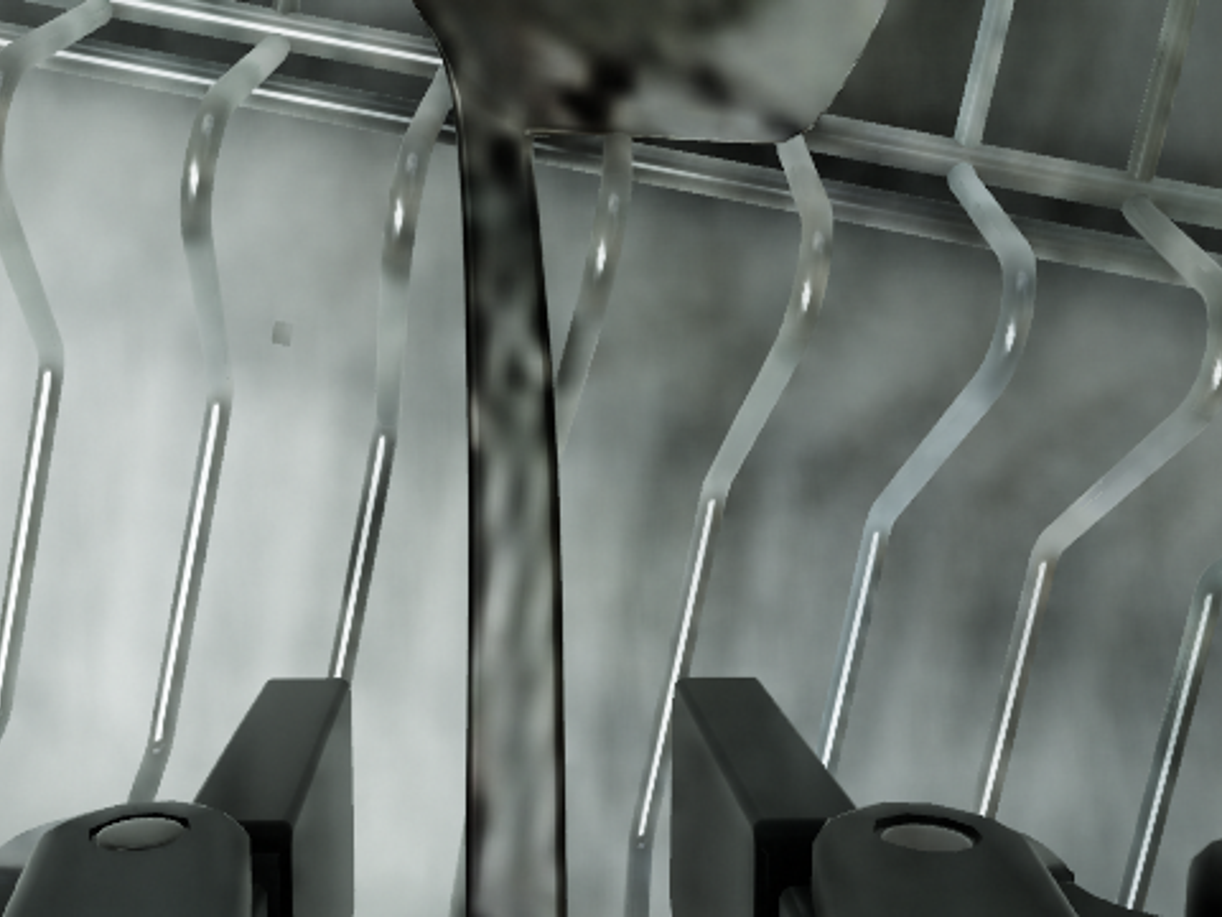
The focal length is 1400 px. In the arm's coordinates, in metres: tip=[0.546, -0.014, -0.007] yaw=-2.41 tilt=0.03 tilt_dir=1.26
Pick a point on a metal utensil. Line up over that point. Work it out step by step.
Metal utensil: pixel (505, 77)
Where the gripper would land: (512, 637)
Gap right in the picture ≈ -0.001 m
Gap up in the picture ≈ 0.069 m
Picture right, in the arm's axes = (cos(yaw), sin(yaw)) = (cos(-2.41), sin(-2.41)) = (-0.744, -0.668)
Picture up, in the arm's axes = (-sin(yaw), cos(yaw)) = (0.668, -0.744)
Move = gap right × picture right + gap up × picture up = -0.001 × (-0.744, -0.668) + 0.069 × (0.668, -0.744) = (0.047, -0.051) m
Goal = tip + move = (0.546, -0.014) + (0.047, -0.051) = (0.593, -0.065) m
Distance to move = √(0.047² + (-0.051)²) = 0.069 m
Lined up already (within 0.02 m)? 0.069 ≥ 0.02, so no
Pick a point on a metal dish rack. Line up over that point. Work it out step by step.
Metal dish rack: pixel (217, 21)
Where the gripper would land: (512, 637)
Gap right in the picture ≈ -0.040 m
Gap up in the picture ≈ 0.080 m
Picture right, in the arm's axes = (cos(yaw), sin(yaw)) = (cos(-2.41), sin(-2.41)) = (-0.744, -0.668)
Picture up, in the arm's axes = (-sin(yaw), cos(yaw)) = (0.668, -0.744)
Move = gap right × picture right + gap up × picture up = -0.040 × (-0.744, -0.668) + 0.080 × (0.668, -0.744) = (0.083, -0.033) m
Goal = tip + move = (0.546, -0.014) + (0.083, -0.033) = (0.629, -0.047) m
Distance to move = √(0.083² + (-0.033)²) = 0.089 m
Lined up already (within 0.02 m)? 0.089 ≥ 0.02, so no
